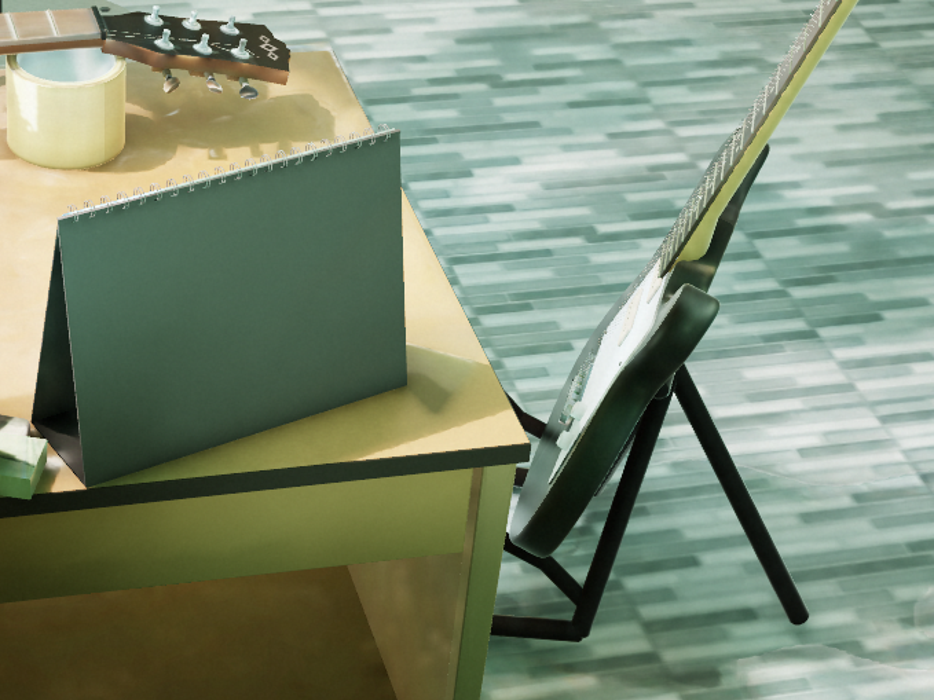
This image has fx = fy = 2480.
Q1. The acoustic guitar at x=218, y=57 and the small green box at x=28, y=458: which is further from the camera?
A1. acoustic guitar

Q2. Which is the more distant of the black floor stand and the desk calendar?
A2. black floor stand

Q3. How distant is the desk calendar at x=271, y=245 from the small green box at x=28, y=458? Give it in m. Digits only.
A3. 0.2

